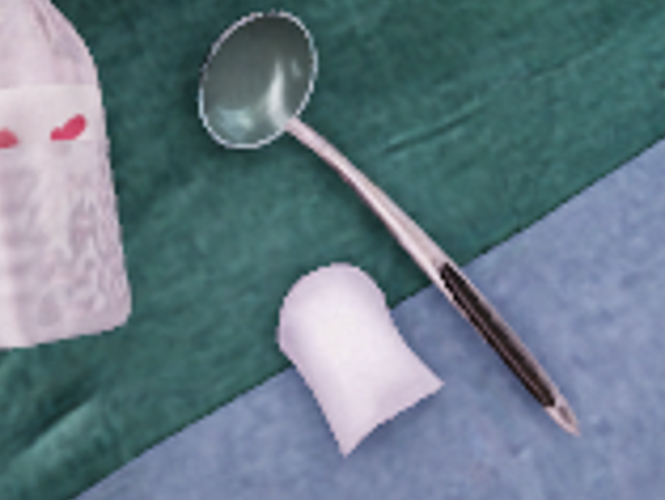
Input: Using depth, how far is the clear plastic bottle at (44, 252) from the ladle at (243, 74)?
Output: 14.6 cm
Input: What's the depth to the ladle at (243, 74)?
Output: 64.0 cm
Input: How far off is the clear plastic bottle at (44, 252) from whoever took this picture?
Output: 56.2 cm
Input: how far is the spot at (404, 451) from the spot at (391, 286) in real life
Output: 8.9 cm
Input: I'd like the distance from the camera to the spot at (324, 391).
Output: 63.9 cm
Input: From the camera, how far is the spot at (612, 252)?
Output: 69.3 cm
